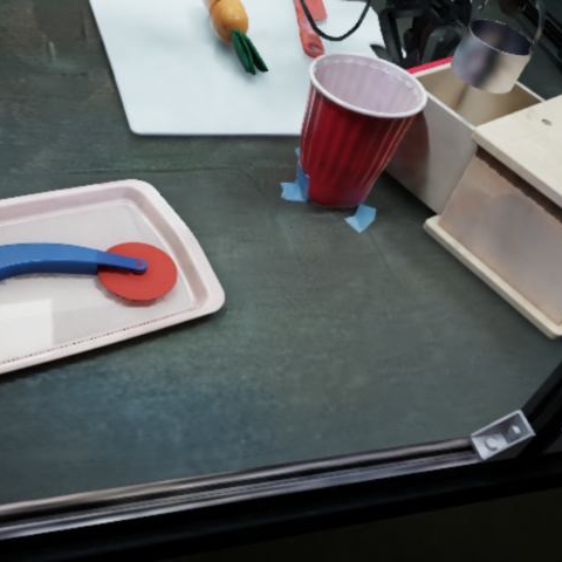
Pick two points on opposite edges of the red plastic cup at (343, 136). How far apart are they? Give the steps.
True size ≈ 13.5 cm
Edges: (314, 203), (379, 58)
Apparent size = √((379 - 314)² + (203 - 58)²) = 159 px
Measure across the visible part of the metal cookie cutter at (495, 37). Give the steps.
True size ≈ 5.5 cm
Edges: (469, 24), (531, 55)
Apparent size = √((531 - 469)² + (55 - 24)²) = 69 px
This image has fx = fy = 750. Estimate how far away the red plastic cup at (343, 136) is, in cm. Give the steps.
Distance from the camera = focal length · true size / apparent size = 750 · 13.5 / 159 = 63.7 cm
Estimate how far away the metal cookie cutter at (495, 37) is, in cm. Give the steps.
Distance from the camera = focal length · true size / apparent size = 750 · 5.5 / 69 = 59.8 cm
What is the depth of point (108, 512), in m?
0.409
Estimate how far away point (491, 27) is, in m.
0.622
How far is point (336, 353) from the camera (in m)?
0.550
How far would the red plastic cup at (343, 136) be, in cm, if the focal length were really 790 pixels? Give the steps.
Distance from the camera = focal length · true size / apparent size = 790 · 13.5 / 159 = 67.1 cm
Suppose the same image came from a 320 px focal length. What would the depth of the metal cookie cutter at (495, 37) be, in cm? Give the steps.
Distance from the camera = focal length · true size / apparent size = 320 · 5.5 / 69 = 25.5 cm
